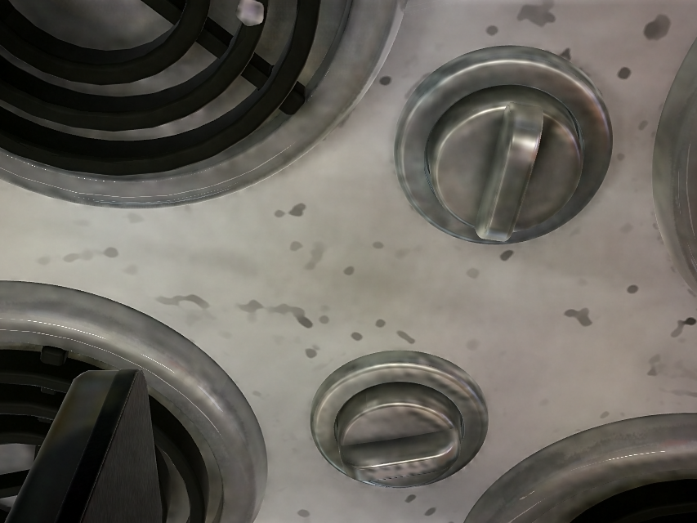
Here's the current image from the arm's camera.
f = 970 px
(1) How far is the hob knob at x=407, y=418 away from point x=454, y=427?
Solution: ~1.4 cm.
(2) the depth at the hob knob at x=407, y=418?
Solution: ~27.6 cm.
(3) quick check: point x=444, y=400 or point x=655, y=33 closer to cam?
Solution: Point x=655, y=33.
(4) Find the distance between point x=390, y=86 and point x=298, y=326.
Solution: ~7.8 cm.
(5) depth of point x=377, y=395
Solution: ~27.7 cm.
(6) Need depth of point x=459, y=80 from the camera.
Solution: ~22.5 cm.
